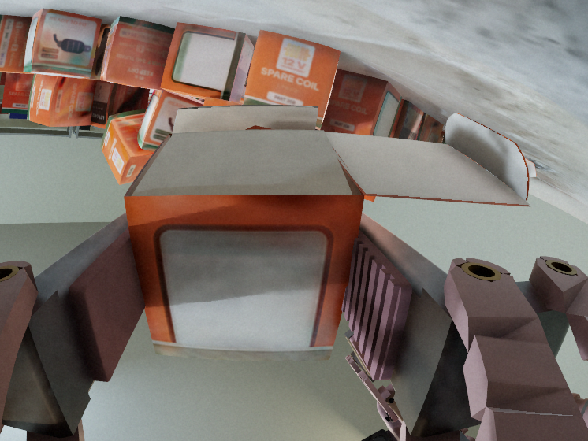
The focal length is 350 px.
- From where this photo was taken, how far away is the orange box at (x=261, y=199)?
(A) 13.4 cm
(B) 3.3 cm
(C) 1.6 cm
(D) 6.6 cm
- (D) 6.6 cm
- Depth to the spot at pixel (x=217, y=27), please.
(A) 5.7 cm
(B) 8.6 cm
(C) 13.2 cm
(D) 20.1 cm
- (D) 20.1 cm
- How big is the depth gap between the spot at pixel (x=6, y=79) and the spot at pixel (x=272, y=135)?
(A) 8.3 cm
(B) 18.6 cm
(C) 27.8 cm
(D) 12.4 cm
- (B) 18.6 cm
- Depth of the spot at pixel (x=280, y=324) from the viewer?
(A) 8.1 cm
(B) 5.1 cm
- (A) 8.1 cm
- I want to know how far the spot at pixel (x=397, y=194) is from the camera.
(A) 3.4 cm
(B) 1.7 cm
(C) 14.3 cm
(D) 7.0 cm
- (D) 7.0 cm
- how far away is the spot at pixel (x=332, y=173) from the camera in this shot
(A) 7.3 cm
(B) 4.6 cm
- (A) 7.3 cm
